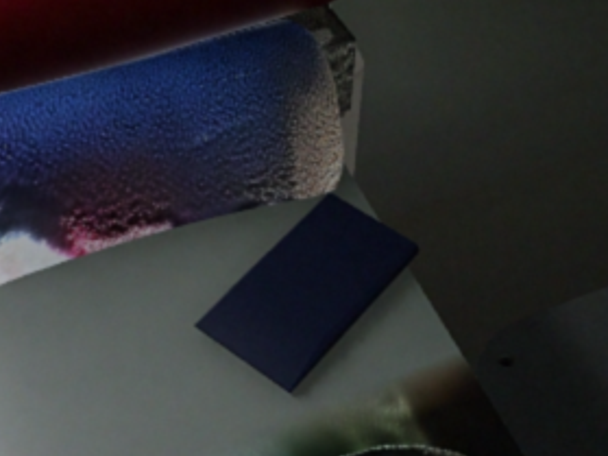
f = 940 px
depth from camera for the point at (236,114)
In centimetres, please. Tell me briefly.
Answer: Maybe 28.4cm.
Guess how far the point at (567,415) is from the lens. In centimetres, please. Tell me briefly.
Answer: About 71.1cm.
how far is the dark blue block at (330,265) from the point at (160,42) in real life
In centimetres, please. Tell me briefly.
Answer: Approximately 8.5cm.
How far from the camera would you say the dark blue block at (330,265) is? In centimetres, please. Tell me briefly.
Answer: Maybe 28.6cm.
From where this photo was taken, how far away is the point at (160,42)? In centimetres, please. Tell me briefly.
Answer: Somewhere near 29.2cm.
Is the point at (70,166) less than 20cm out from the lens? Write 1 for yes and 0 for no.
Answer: 0
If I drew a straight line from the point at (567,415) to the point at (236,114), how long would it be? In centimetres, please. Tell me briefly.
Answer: Roughly 51.2cm in a straight line.
